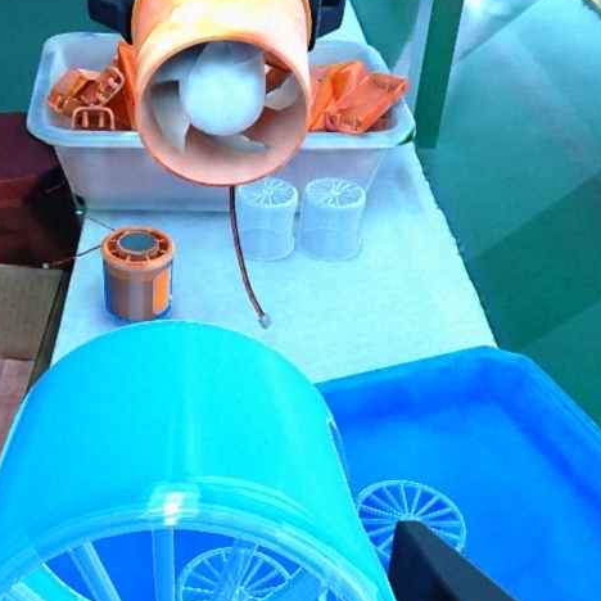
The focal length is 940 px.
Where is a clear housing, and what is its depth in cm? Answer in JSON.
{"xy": [331, 226], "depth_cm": 81.7}
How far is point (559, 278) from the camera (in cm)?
83.8
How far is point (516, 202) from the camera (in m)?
0.951
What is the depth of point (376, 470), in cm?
53.9
